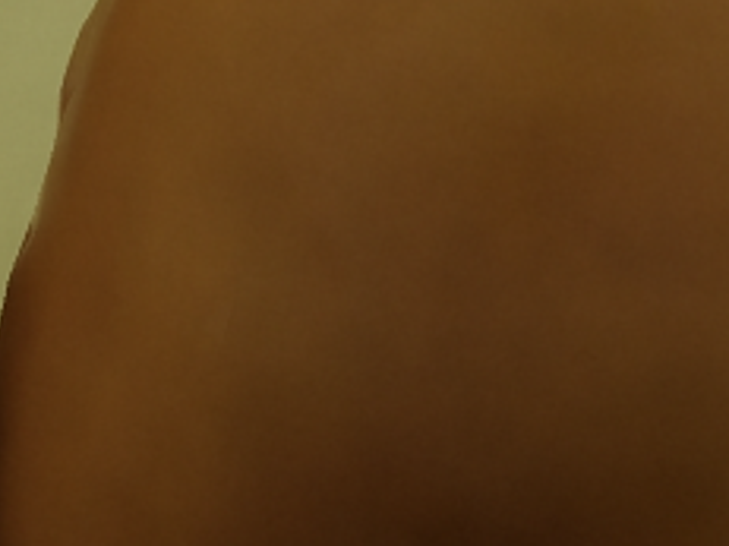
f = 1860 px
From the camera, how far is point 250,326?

roughly 2.3 inches

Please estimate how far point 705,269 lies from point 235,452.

roughly 0.6 inches

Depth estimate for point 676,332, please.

roughly 2.3 inches

